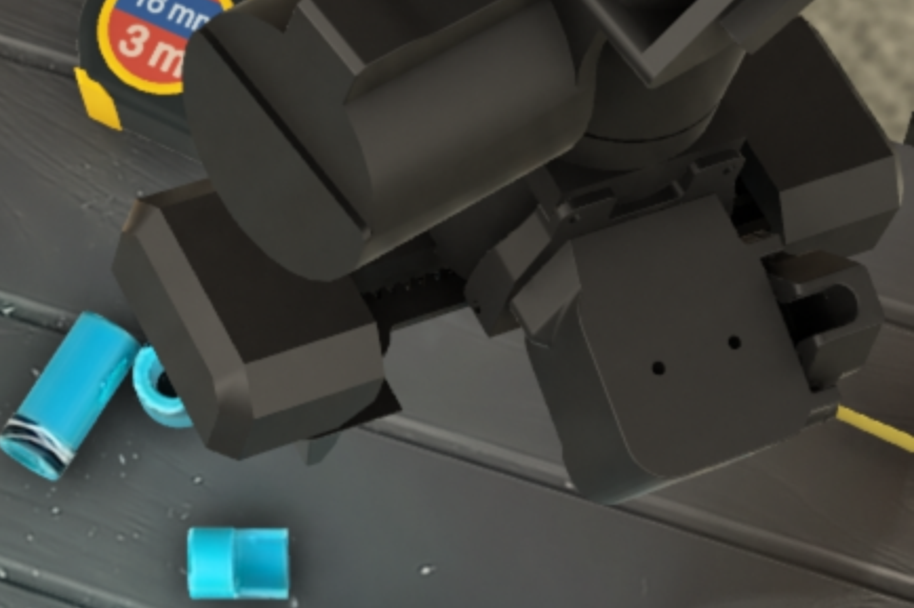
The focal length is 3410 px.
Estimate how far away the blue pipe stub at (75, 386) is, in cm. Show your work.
Real size: about 5.2 cm
Endpoints: (24, 464), (117, 324)
Apparent size = sqrt((117 - 24)^2 + (464 - 324)^2) = 168 px
Distance from the camera = focal length * real size / apparent size = 3410 * 5.2 / 168 = 105.5 cm
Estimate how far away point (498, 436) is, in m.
1.023
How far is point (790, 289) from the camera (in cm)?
74.8
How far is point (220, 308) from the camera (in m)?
0.749
